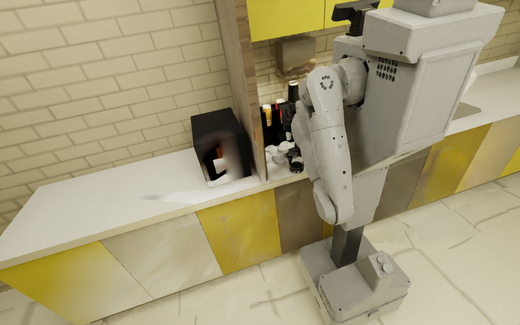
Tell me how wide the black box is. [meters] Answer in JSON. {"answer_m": 0.26}
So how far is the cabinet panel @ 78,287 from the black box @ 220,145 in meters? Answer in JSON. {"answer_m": 1.19}
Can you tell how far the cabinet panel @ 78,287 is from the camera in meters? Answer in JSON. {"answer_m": 1.31}
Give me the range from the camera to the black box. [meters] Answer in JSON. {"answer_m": 1.14}
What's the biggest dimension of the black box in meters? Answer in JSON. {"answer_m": 0.45}
